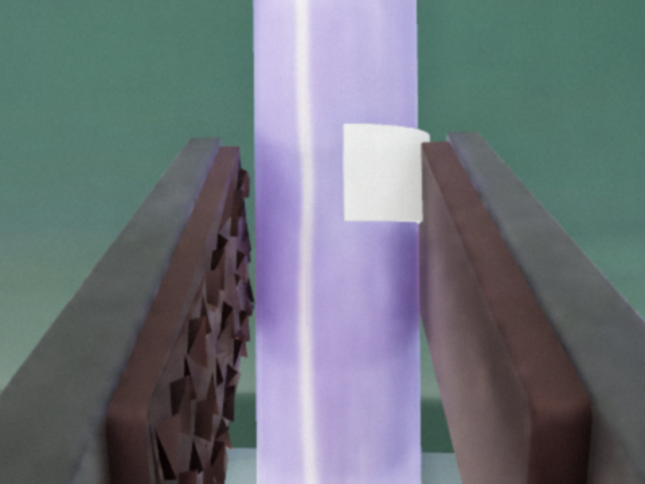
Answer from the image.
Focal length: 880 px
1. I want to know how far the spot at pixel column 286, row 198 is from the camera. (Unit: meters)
The camera is 0.090 m from the spot at pixel column 286, row 198.
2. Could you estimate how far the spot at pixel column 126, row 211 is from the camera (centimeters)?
About 15.8 cm from the camera.
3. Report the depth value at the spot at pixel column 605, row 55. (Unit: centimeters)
I'd estimate 15.2 cm.
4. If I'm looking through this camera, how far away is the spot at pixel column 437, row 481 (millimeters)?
Approximately 136 mm.
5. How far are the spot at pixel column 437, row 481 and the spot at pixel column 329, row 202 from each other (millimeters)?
I'd say 65 mm.
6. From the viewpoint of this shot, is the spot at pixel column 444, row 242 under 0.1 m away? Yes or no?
yes
